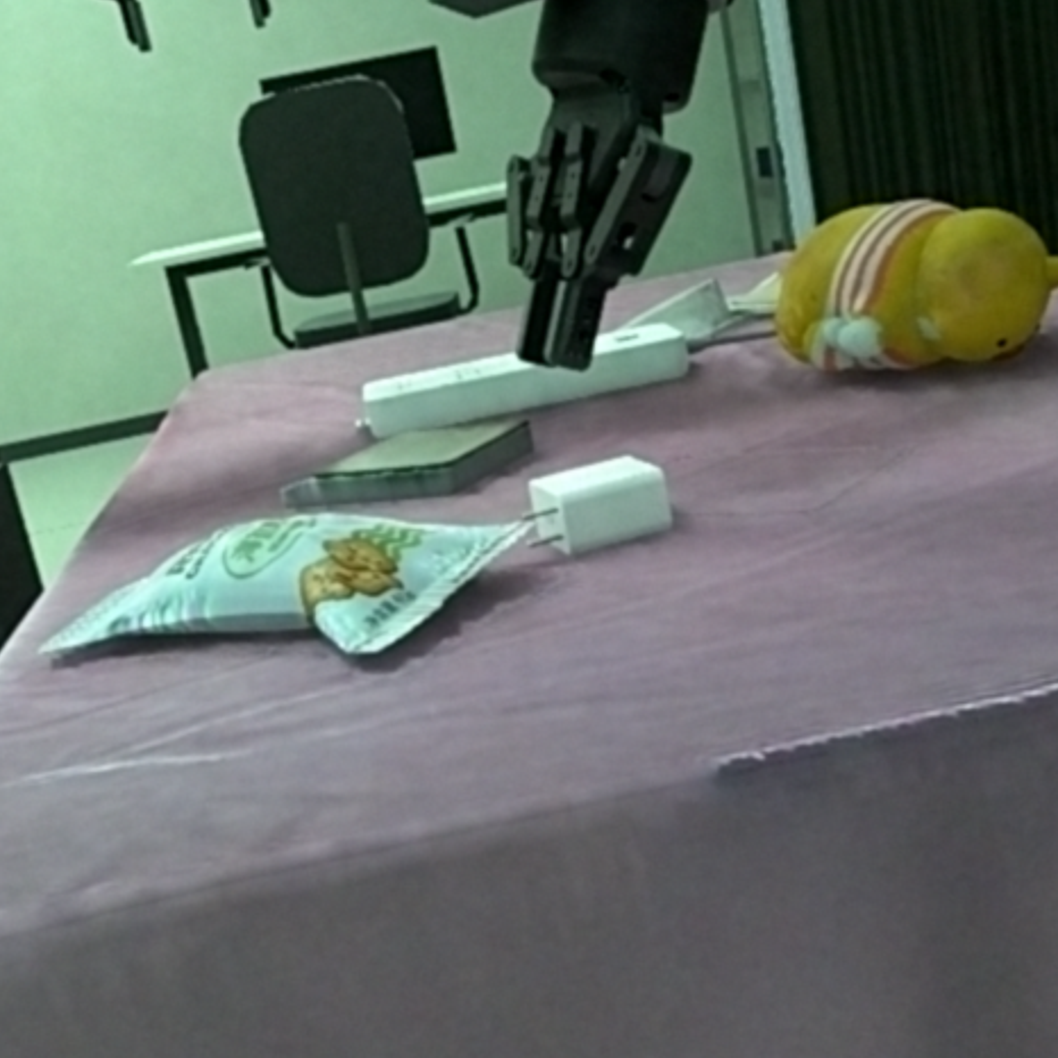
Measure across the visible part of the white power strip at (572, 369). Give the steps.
Actual size: about 25.3 cm
Edges: (366, 412), (705, 342)
Apparent size = sqrt((705 - 366)^2 + (412 - 342)^2) = 346 px
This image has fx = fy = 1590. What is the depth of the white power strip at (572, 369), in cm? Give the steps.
Depth = focal length * actual size / apparent size = 1590 * 25.3 / 346 = 116.3 cm
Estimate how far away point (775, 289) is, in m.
1.407
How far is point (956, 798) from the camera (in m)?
0.464
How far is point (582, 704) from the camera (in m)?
0.527
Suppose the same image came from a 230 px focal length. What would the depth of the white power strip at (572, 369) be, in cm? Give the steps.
Depth = focal length * actual size / apparent size = 230 * 25.3 / 346 = 16.8 cm
